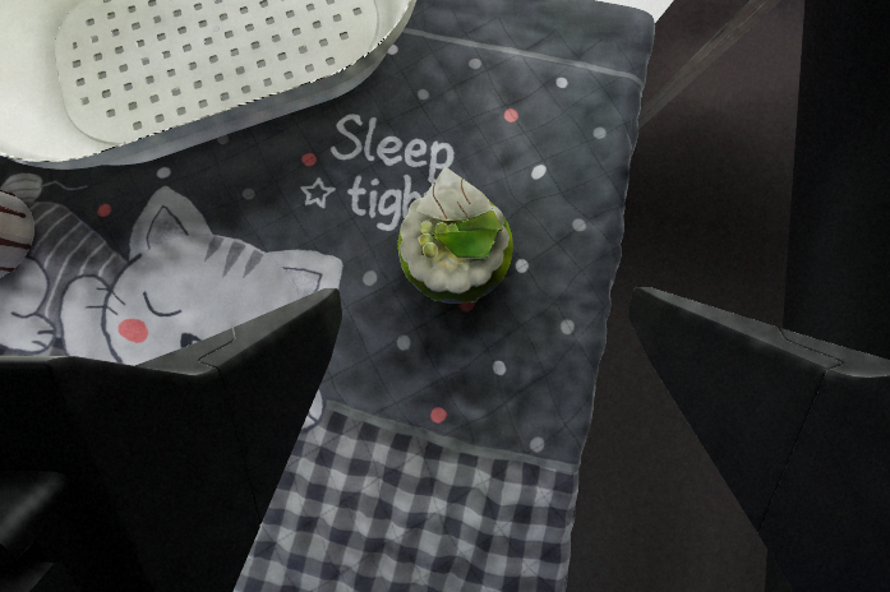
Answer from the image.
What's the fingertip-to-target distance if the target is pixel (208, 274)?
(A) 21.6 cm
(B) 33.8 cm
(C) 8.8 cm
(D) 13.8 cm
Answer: A
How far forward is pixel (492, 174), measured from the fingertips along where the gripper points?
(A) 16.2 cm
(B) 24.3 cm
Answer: A
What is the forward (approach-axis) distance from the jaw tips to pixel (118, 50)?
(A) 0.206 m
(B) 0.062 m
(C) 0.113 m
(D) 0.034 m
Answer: A
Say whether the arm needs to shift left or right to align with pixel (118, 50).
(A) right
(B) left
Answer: B
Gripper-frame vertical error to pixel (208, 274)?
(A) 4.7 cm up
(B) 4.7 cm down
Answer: B
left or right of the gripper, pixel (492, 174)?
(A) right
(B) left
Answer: A
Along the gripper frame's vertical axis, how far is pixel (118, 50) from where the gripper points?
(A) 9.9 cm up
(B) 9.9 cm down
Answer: A
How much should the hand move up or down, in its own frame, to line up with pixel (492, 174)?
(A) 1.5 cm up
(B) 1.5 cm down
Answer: A
